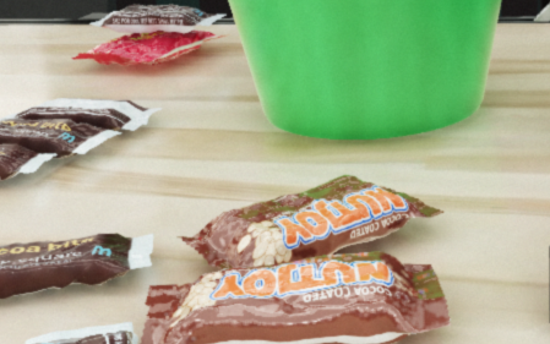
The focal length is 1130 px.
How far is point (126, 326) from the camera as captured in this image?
0.346 metres

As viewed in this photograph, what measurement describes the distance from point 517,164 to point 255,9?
0.448 ft

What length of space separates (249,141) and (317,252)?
0.158m

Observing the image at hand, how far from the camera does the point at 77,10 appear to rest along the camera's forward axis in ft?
6.681

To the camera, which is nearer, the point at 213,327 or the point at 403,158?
the point at 213,327

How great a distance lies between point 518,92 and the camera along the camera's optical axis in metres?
0.568

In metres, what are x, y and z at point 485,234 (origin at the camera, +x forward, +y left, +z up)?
(0.404, -0.076, -0.023)

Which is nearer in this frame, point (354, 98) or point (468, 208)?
point (468, 208)

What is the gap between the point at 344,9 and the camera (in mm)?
483

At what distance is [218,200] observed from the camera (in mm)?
462

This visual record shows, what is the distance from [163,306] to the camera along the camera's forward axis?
0.348 metres

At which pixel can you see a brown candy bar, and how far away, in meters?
(292, 228), 0.379 meters

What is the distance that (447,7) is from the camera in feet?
1.609

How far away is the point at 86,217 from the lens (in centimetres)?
45.7

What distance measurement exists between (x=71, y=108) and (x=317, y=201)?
0.206 meters

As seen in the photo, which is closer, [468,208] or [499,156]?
[468,208]

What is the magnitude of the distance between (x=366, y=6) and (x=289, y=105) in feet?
0.220

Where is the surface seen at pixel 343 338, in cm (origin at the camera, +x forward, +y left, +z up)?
(32.4, -2.0, -4.8)
